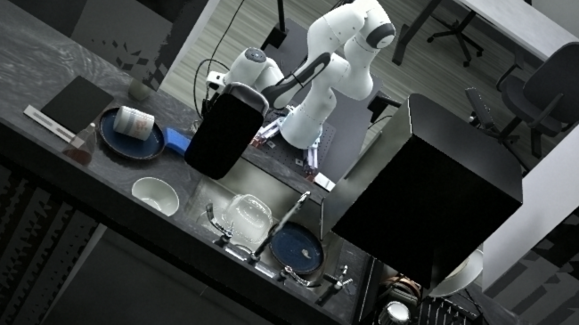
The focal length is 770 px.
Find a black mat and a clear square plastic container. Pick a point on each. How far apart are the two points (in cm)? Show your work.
Black mat: pixel (79, 101), depth ≈ 239.4 cm
Clear square plastic container: pixel (252, 227), depth ≈ 255.3 cm
Gap across the image ≈ 67.0 cm
Depth gap = 255.3 - 239.4 = 15.9 cm
Total distance = sqrt(gap across the image^2 + depth gap^2) = sqrt(67.0^2 + 15.9^2) = 68.9 cm
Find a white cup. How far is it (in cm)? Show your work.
Position in the image: (127, 126)
Edge pixels: (115, 117), (151, 129)
Size in pixels = sqrt((151 - 115)^2 + (129 - 117)^2) = 38 px
Physical size ≈ 11.5 cm
Distance = focal length * physical size / size in pixels = 770 * 11.5 / 38 = 233.0 cm
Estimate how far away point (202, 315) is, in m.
3.01
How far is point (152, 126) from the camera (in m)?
2.47
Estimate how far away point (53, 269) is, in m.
2.29
